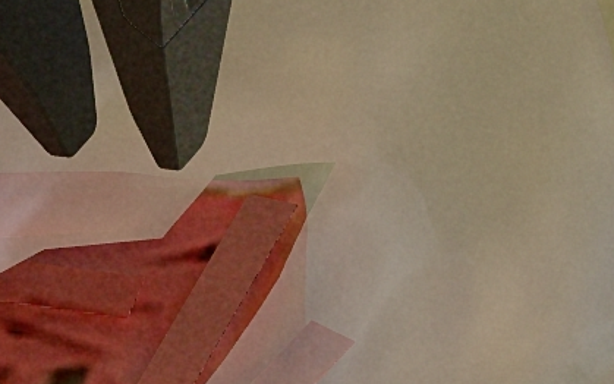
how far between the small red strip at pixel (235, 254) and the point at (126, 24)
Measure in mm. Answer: 115 mm.
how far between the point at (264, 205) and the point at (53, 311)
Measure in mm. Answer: 43 mm.
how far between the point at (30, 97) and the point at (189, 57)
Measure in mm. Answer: 30 mm.
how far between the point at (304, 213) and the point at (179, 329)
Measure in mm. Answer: 36 mm.
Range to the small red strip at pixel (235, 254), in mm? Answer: 1082 mm.
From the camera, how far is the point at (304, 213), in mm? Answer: 1090 mm.
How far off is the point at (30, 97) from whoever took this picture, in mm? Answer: 1003 mm.
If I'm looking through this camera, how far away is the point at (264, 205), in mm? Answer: 1089 mm.
